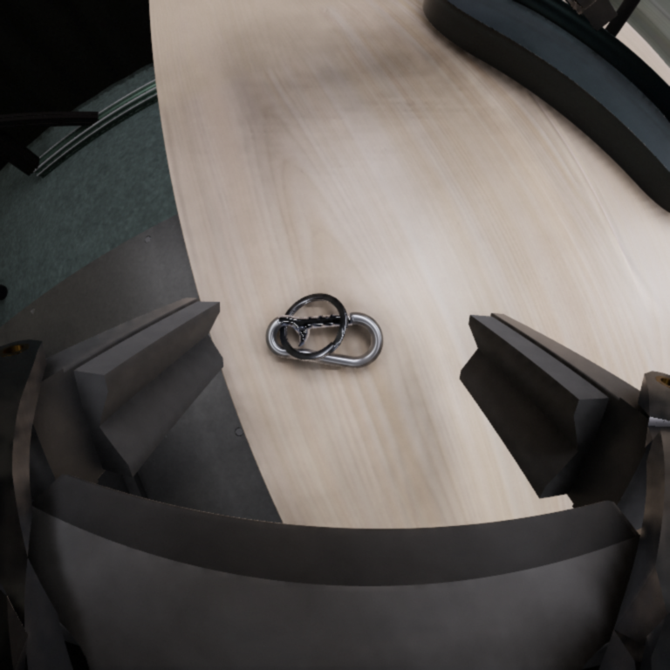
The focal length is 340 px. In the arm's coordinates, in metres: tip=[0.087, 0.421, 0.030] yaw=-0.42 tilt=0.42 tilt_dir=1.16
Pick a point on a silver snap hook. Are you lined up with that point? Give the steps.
Silver snap hook: at (320, 355)
Going straight down, the gripper lands at: (343, 337)
Error right in the image ≈ -0.009 m
Error up in the image ≈ -0.007 m
Image right, in the arm's axes = (cos(yaw), sin(yaw)) = (cos(-0.42), sin(-0.42)) = (0.913, -0.408)
Image up, in the arm's axes = (-sin(yaw), cos(yaw)) = (0.408, 0.913)
Move = error right × image right + error up × image up = -0.009 × (0.913, -0.408) + (-0.007) × (0.408, 0.913) = (-0.011, -0.003) m
Target = tip + move = (0.087, 0.421) + (-0.011, -0.003) = (0.076, 0.418) m
Distance to move = √((-0.011)² + (-0.003)²) = 0.011 m
Lined up (within 0.02 m)? 0.011 < 0.02, so yes
